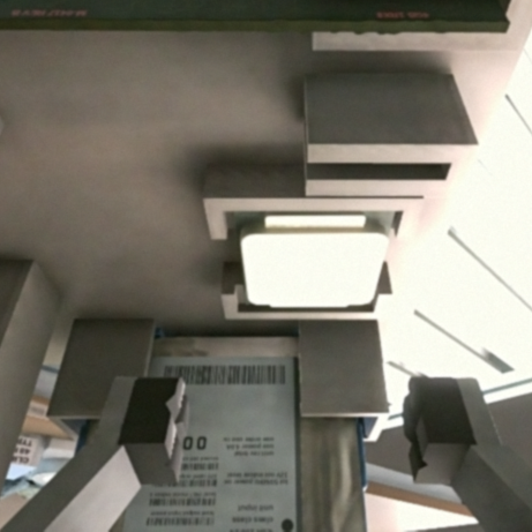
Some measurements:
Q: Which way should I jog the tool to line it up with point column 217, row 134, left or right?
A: left
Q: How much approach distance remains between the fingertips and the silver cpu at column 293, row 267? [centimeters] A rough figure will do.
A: 4
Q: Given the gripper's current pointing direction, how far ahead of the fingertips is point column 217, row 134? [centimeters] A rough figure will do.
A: 5
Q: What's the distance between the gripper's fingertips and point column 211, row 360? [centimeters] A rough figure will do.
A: 9
